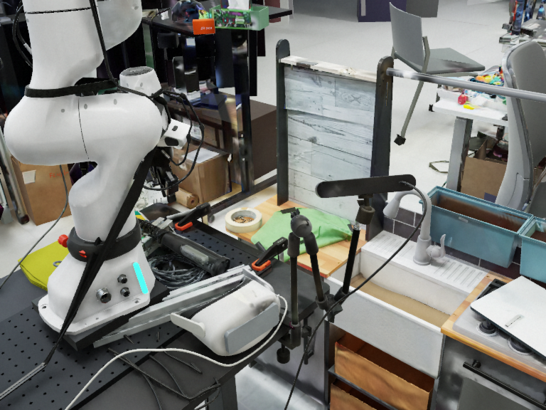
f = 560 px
Which one is more distant from the lens: the white panel at (517, 319) or the headset at (228, 329)?
Answer: The white panel.
How far apart are the white panel at (517, 319) and the beige masking tape roll at (251, 212) in real space, point to point?
Answer: About 0.82m.
Find the distance between the headset at (228, 329) and the spot at pixel (319, 181).
Answer: About 0.82m.
How far off is the spot at pixel (375, 302) from the spot at pixel (156, 198)?
Answer: About 1.67m.
Need to know if the spot at pixel (57, 360) is further from the camera than the beige masking tape roll at (251, 212). (Y/N)
Answer: N.
